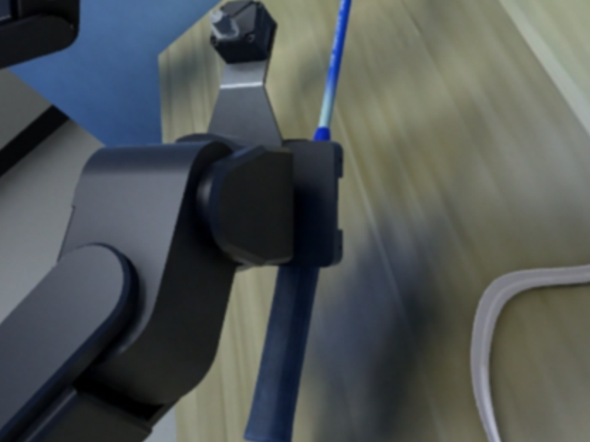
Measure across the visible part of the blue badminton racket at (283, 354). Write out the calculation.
Actual span: about 2.5 cm
Edges: (261, 351), (304, 358)
Apparent span = sqrt((304 - 261)^2 + (358 - 351)^2) = 44 px
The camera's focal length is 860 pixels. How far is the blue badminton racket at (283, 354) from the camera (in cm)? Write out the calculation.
Distance from the camera = focal length * actual span / apparent span = 860 * 2.5 / 44 = 48.9 cm
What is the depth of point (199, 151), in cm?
36.4
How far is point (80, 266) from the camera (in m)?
0.35
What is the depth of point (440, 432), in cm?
48.2
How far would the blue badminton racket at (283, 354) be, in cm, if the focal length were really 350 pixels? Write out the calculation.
Distance from the camera = focal length * actual span / apparent span = 350 * 2.5 / 44 = 19.9 cm
